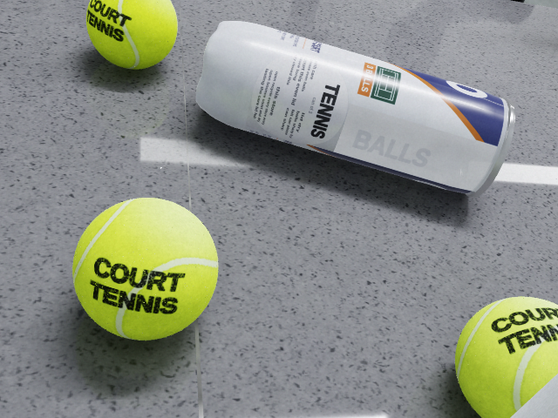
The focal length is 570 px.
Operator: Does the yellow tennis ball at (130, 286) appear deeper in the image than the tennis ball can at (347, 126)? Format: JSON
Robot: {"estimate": false}
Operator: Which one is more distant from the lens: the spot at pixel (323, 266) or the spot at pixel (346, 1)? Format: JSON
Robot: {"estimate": "spot at pixel (346, 1)"}
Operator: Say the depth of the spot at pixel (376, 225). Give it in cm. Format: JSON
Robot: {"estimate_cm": 38.1}
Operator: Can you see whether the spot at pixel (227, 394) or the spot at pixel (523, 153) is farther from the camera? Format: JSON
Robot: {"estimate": "spot at pixel (523, 153)"}
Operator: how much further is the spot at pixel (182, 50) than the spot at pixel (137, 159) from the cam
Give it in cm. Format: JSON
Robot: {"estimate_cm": 11.1}
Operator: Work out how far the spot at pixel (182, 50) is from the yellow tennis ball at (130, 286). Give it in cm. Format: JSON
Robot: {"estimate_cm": 30.0}
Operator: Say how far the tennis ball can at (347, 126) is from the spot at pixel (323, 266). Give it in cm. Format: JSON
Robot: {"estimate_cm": 9.7}
